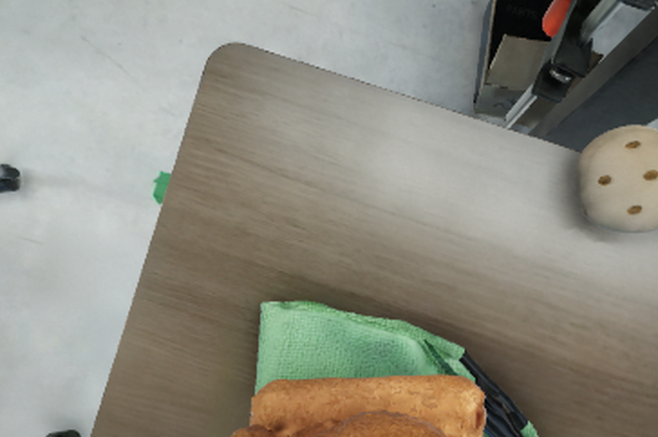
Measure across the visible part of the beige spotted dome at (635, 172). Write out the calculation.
True size ~ 5.2 cm
Edge pixels: (635, 124), (635, 232)
Apparent size = 232 - 124 = 108 px
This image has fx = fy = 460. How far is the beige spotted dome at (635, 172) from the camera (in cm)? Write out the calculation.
Distance from the camera = focal length * true size / apparent size = 460 * 5.2 / 108 = 22.1 cm
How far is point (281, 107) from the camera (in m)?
0.239
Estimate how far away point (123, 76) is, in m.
0.931
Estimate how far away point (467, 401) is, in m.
0.191
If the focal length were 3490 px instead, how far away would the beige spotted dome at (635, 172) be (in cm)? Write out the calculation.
Distance from the camera = focal length * true size / apparent size = 3490 * 5.2 / 108 = 168.0 cm
